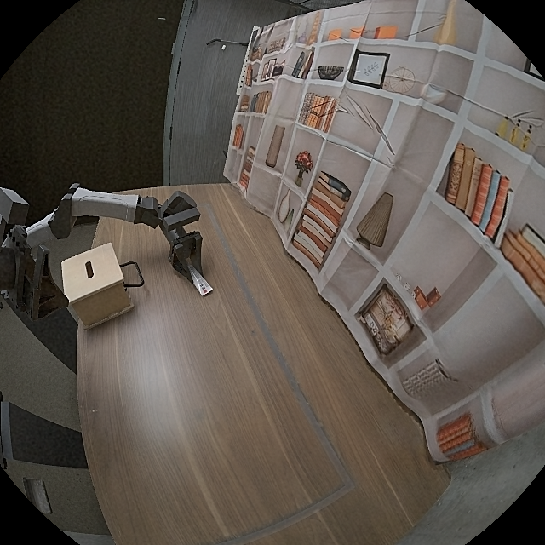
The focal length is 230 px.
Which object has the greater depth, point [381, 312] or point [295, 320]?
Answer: point [295, 320]
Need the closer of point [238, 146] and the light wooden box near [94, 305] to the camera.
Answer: the light wooden box near [94, 305]
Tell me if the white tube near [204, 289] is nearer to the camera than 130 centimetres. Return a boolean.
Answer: true
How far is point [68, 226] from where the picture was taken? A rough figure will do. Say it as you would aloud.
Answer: forty-one centimetres
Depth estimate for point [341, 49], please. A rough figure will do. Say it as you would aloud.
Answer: forty centimetres
